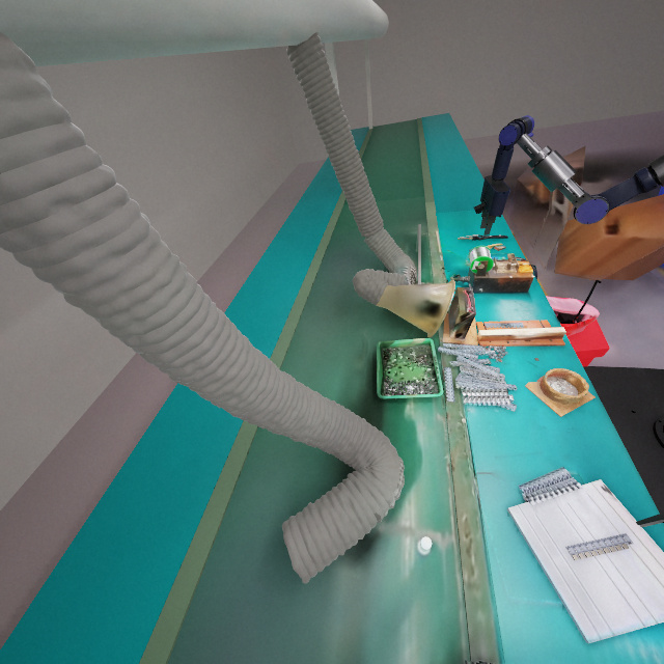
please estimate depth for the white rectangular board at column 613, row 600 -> 16.6 inches
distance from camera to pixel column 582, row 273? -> 63.3 inches
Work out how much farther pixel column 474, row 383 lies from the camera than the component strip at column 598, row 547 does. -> 9.7 inches
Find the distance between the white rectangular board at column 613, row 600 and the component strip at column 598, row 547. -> 2.7 inches
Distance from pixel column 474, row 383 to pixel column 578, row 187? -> 27.1 inches
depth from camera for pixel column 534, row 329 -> 30.3 inches
